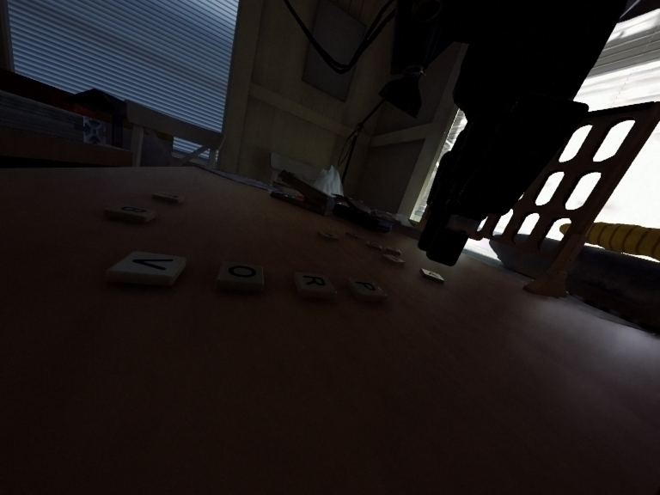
| closer to camera (the white letter tile at x=142, y=273 vs the stapler at x=324, y=207) | the white letter tile |
| estimated depth of the chair at x=149, y=117 | 1.01m |
| dist the spot at x=411, y=237 to the white letter tile at x=142, y=273 | 0.47m |
| the remote control at x=376, y=223 camera depth | 0.35m |
| line length the chair at x=149, y=117 to the remote control at x=376, y=223 | 1.33m |
| the floor lamp at x=394, y=94 vs the spot at x=406, y=235 nearer camera | the spot at x=406, y=235 |
| camera depth of the spot at x=397, y=484 | 0.04m |
